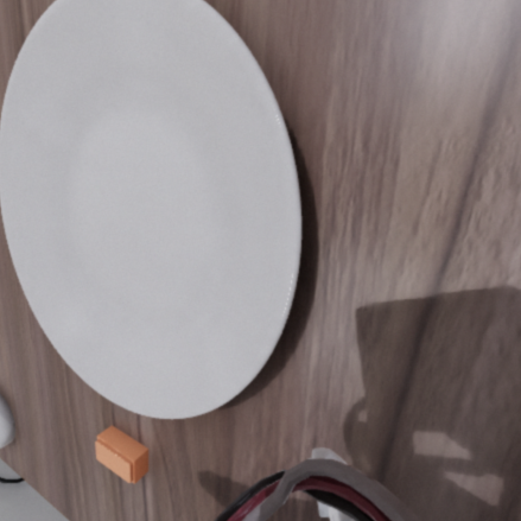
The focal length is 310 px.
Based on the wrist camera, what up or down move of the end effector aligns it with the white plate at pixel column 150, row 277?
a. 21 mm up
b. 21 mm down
a
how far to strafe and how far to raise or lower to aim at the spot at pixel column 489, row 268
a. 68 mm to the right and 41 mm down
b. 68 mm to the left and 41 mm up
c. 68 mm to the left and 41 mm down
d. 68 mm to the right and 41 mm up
d
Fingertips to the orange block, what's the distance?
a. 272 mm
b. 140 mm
b
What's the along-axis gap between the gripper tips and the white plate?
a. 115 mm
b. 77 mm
b
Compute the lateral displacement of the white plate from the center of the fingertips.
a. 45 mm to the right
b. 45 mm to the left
b
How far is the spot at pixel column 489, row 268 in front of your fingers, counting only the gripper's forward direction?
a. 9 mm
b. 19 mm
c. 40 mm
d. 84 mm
b
